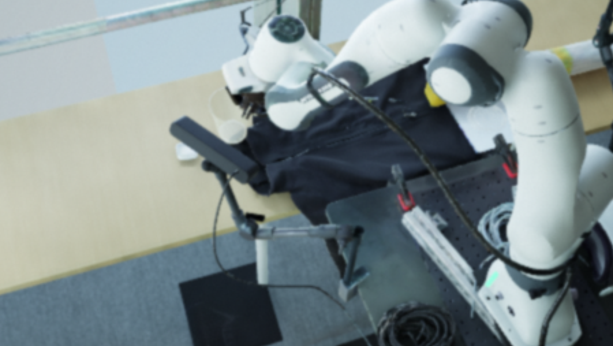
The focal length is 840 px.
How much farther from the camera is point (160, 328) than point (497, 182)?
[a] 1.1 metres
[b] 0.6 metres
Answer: b
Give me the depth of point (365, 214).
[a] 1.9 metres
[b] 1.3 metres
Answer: a
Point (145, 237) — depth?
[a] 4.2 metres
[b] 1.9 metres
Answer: b
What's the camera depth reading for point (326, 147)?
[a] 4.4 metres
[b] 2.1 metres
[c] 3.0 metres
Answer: b
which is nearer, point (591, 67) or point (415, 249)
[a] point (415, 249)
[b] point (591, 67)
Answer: a
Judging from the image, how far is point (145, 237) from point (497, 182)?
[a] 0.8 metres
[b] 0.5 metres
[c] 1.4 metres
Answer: a
